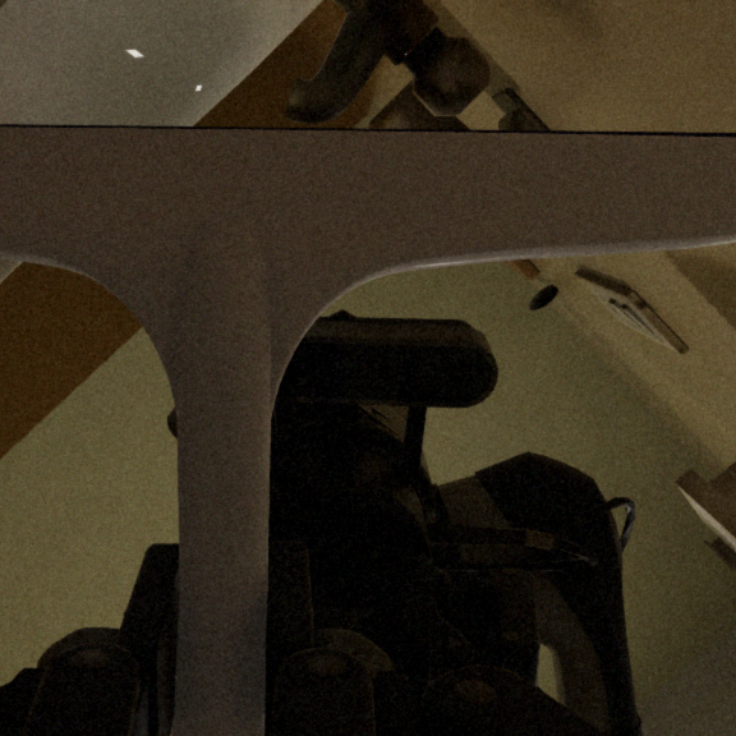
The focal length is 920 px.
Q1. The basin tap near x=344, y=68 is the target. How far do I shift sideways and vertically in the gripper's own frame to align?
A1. Right 41 mm / up 116 mm

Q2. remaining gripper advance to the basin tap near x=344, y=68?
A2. 369 mm

